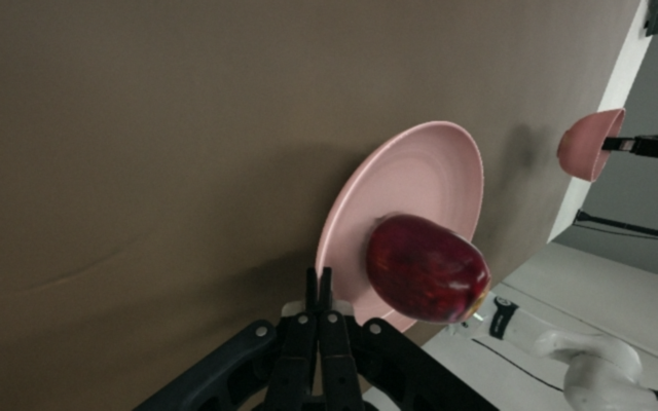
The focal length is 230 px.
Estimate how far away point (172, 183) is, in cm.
14.5
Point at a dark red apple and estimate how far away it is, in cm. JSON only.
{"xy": [410, 258], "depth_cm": 14.6}
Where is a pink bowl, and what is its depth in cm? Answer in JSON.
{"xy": [589, 162], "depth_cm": 36.9}
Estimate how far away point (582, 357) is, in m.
0.591
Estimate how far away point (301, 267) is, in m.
0.224
